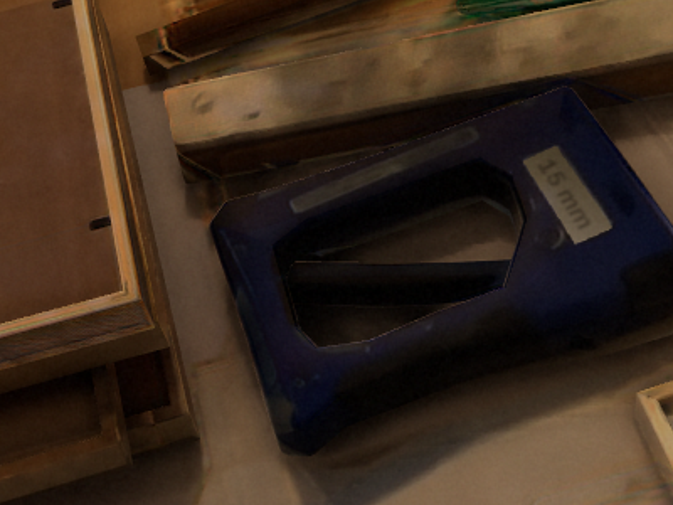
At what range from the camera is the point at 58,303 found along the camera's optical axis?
1.794 ft

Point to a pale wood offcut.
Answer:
(312, 122)

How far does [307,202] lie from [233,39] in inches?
5.23

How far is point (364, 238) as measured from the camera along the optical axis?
62.9 cm

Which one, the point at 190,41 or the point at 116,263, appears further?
the point at 190,41

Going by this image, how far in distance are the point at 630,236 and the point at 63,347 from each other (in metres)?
0.24

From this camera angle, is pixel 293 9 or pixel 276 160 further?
pixel 293 9

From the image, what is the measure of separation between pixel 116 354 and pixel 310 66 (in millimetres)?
179

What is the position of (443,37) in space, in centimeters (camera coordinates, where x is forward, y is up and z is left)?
(65.9, 10.0, -5.0)

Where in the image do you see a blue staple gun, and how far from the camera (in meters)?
(630,261), 0.575 meters

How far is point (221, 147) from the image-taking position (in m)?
0.65

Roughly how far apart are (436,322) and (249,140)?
13.8 cm

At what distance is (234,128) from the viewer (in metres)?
0.65

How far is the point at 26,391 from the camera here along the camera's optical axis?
573 mm

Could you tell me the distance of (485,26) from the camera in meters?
0.66

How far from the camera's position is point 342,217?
614 millimetres

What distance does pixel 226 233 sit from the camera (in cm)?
61.2

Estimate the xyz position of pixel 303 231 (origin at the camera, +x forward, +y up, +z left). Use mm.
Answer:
(611, 9, 14)

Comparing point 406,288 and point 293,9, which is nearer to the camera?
point 406,288
